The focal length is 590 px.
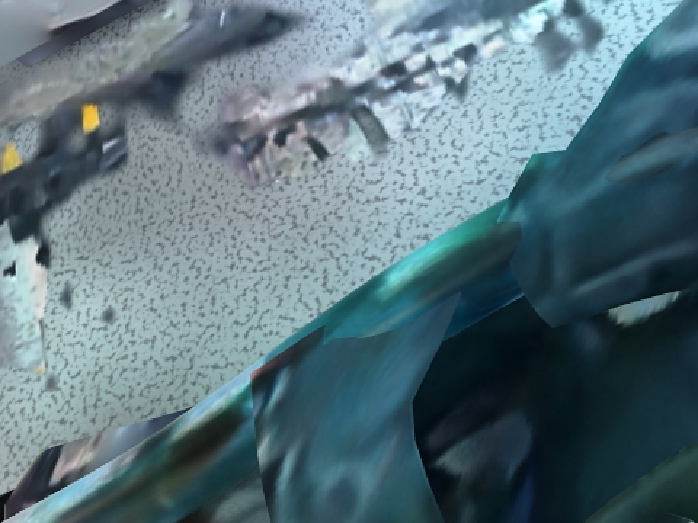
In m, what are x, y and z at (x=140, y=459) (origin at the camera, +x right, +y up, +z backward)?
(-0.059, -0.056, -0.168)

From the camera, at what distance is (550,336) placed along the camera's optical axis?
0.544ft

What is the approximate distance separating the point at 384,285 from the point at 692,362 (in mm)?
82

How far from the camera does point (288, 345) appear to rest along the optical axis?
16.4cm

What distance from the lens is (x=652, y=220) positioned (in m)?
0.146

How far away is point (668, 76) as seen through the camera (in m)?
0.154

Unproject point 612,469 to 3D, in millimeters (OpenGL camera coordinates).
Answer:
(66, -52, -147)

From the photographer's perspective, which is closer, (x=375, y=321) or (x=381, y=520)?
(x=381, y=520)

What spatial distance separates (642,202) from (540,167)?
0.087 feet

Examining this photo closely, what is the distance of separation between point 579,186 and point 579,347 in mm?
45

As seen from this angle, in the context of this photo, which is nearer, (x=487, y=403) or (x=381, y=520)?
(x=381, y=520)

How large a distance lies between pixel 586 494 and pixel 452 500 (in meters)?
0.038

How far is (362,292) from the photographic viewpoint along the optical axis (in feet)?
0.533

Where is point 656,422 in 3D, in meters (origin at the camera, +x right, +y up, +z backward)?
(0.078, -0.041, -0.148)

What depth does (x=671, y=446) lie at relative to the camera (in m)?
0.145

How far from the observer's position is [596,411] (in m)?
0.156

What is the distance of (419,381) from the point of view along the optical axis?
0.145m

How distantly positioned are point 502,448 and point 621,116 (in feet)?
0.314

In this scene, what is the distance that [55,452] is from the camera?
43.4 cm

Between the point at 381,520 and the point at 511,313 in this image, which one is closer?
the point at 381,520
